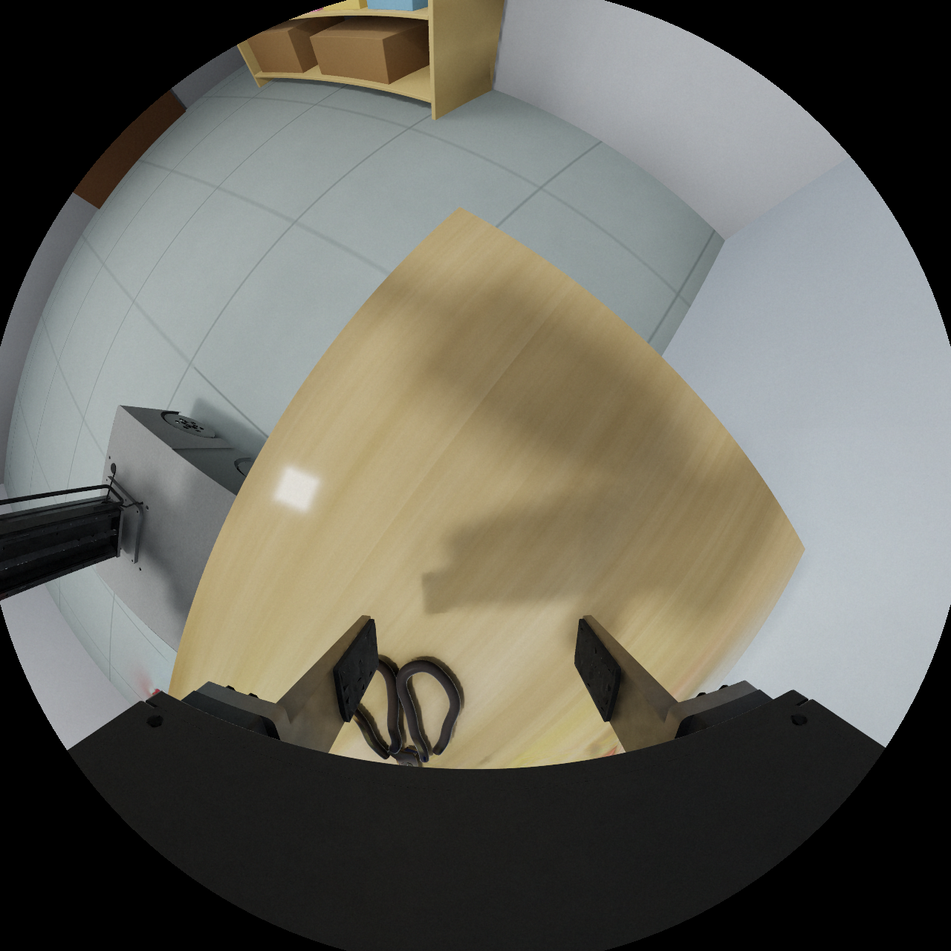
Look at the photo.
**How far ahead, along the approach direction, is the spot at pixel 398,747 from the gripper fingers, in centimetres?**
4.4 centimetres.

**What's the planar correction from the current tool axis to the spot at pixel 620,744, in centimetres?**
11.5 centimetres to the right, 14.1 centimetres down.

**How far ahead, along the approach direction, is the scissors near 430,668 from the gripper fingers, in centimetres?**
4.1 centimetres.

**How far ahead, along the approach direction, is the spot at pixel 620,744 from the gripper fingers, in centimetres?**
6.1 centimetres.

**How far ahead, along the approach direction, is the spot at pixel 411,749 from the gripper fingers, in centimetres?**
5.0 centimetres.

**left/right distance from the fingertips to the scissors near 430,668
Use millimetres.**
27 millimetres to the left.

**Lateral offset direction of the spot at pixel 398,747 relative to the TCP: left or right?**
Left.

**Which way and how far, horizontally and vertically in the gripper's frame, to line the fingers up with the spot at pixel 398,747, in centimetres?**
5.4 centimetres to the left, 11.5 centimetres down.

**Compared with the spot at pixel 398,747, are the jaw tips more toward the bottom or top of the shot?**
Top.

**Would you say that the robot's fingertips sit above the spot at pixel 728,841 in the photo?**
Yes.

